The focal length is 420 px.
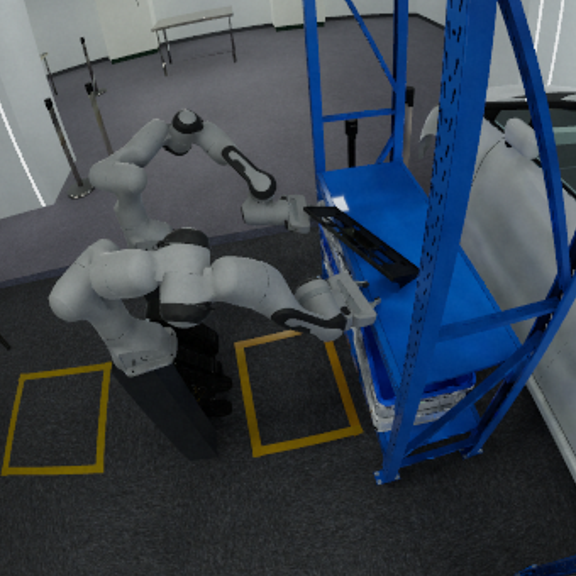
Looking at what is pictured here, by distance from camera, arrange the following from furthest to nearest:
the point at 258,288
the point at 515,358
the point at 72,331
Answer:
the point at 72,331
the point at 515,358
the point at 258,288

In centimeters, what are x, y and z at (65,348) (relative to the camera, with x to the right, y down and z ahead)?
(-136.8, 38.8, 233.1)

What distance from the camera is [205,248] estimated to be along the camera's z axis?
0.90 m

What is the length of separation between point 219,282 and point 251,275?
0.07 meters

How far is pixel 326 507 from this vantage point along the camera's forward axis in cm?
161.1

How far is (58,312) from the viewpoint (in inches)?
37.10

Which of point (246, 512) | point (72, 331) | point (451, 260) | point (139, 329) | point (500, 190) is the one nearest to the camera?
point (451, 260)

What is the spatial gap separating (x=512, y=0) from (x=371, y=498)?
1.76 m

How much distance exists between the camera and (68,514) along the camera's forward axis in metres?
1.64

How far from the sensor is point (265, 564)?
57.75 inches

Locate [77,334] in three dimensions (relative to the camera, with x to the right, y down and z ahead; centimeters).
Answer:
(-131.3, 30.8, 239.5)

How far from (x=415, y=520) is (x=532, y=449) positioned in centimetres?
63.6

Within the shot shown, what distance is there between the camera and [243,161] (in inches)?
58.07

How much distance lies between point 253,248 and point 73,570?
2156 millimetres

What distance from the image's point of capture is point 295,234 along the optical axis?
9.150ft

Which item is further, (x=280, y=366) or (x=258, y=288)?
(x=280, y=366)

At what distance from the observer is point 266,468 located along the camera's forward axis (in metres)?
1.76

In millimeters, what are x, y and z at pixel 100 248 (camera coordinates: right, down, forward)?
(-484, -94, 1011)

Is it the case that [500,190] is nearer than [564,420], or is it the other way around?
[564,420]

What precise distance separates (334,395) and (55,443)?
1.49 metres

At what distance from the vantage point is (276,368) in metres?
2.11

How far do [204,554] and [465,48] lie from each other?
187.8 cm
